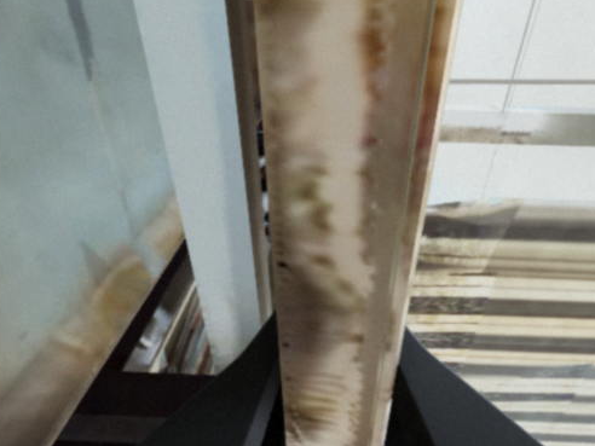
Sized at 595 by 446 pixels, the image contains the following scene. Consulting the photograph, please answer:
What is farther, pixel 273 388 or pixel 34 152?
pixel 34 152

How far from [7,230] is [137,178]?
0.300ft

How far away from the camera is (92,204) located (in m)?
0.19

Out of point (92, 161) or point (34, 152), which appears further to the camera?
point (92, 161)

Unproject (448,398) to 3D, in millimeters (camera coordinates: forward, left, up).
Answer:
(60, -24, -28)

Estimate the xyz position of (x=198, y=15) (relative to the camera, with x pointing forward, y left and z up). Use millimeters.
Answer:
(79, 19, 41)

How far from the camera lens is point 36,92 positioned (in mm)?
158

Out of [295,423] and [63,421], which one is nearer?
[295,423]

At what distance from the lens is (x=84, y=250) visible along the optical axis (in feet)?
0.62

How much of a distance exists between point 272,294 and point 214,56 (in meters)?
0.15

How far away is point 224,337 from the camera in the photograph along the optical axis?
0.428 ft

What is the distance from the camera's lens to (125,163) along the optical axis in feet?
0.72

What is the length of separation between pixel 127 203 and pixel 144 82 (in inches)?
2.87

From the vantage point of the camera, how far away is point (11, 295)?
0.488ft

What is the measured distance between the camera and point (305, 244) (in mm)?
62

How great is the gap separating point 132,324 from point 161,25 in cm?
17.1

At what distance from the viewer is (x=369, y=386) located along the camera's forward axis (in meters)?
0.08
